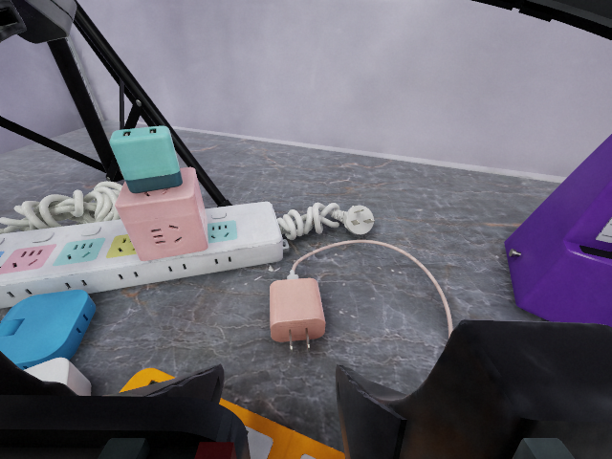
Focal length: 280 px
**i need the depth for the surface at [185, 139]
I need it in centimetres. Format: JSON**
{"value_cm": 58.9}

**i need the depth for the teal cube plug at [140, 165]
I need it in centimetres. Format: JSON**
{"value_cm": 21.7}

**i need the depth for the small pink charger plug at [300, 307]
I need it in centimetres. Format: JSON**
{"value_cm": 21.9}

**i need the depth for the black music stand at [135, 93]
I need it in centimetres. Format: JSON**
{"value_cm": 29.9}

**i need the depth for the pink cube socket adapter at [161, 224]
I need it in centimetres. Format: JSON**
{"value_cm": 23.5}

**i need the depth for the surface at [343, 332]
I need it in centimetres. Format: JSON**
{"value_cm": 23.3}

